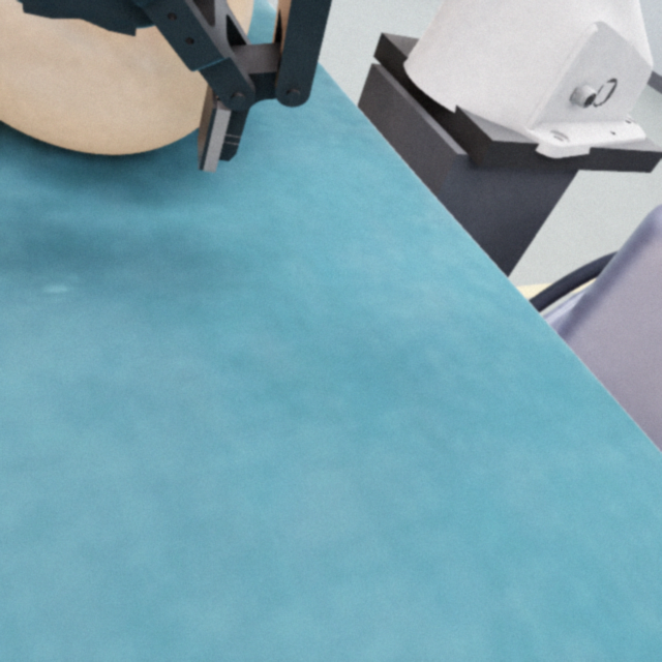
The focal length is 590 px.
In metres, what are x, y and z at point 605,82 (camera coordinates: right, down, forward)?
(0.209, -0.189, 0.450)

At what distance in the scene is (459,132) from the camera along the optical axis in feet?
1.43

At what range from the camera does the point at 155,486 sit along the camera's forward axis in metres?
0.18

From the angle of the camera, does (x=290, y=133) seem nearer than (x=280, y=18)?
No

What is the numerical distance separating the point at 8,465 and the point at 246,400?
0.253 ft

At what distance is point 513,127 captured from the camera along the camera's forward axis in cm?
43.3

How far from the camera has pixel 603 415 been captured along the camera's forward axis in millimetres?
268

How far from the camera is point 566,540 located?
213mm

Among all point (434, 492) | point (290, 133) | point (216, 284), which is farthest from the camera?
point (290, 133)

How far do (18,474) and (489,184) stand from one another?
397mm

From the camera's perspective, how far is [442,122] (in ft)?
1.48

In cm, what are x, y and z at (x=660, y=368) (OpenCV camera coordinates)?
(24.0, 2.7, 42.9)

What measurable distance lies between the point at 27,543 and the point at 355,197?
0.24 meters

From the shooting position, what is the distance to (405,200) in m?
0.35

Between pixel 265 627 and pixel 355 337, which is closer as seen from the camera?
pixel 265 627

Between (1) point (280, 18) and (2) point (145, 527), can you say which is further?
(1) point (280, 18)

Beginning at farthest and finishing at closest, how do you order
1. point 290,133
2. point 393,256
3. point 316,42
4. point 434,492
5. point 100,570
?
1. point 290,133
2. point 393,256
3. point 434,492
4. point 316,42
5. point 100,570

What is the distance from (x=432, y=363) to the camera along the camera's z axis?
25.8cm

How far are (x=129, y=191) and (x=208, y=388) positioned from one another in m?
0.12

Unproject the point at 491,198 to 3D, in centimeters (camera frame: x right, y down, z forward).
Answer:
(13.0, -10.8, 47.9)

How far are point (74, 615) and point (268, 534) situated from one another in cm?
5.6

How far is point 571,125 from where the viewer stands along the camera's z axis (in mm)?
465

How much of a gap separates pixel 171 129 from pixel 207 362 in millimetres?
113
